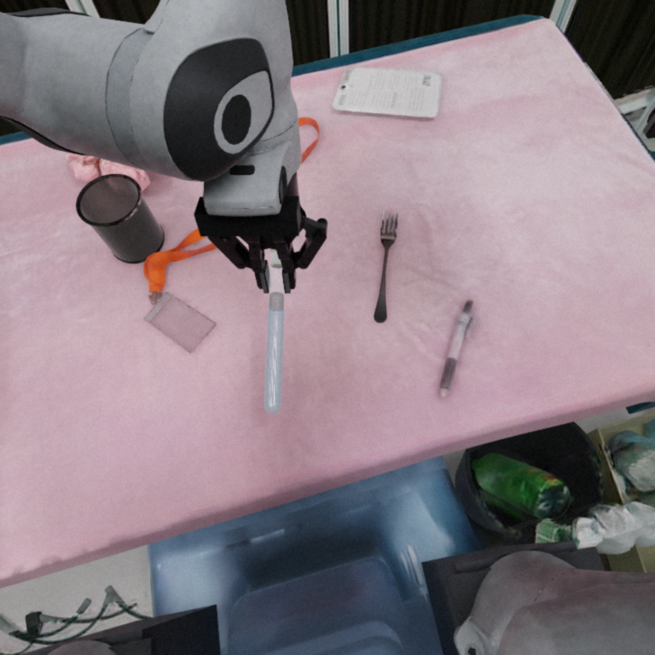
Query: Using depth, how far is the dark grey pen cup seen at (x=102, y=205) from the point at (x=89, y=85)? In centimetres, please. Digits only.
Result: 45.3
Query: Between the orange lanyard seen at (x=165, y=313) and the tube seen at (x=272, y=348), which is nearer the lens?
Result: tube
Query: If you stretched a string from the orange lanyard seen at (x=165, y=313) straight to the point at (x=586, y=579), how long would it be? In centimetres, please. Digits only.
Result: 58.7
